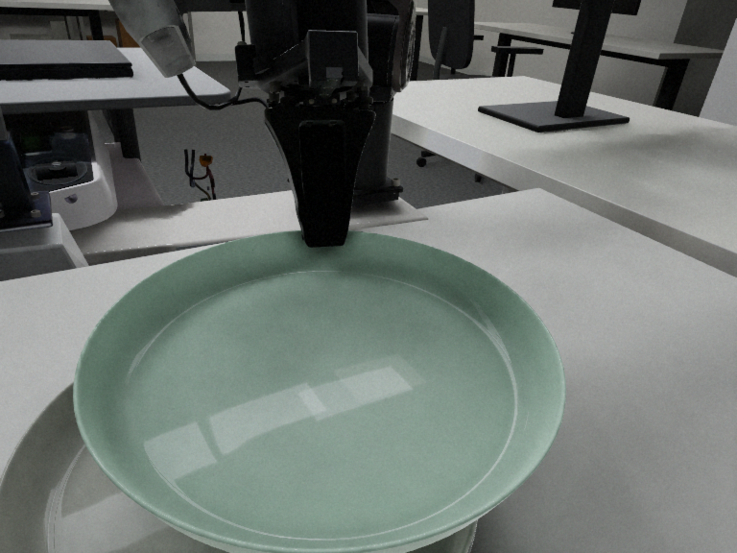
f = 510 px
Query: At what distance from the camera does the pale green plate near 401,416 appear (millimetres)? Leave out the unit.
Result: 194
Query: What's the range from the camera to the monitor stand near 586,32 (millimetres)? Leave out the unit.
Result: 805
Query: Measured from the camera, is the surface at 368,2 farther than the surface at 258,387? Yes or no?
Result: yes
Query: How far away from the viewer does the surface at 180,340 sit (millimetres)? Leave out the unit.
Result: 225
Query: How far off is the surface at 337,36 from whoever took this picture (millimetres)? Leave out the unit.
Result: 201
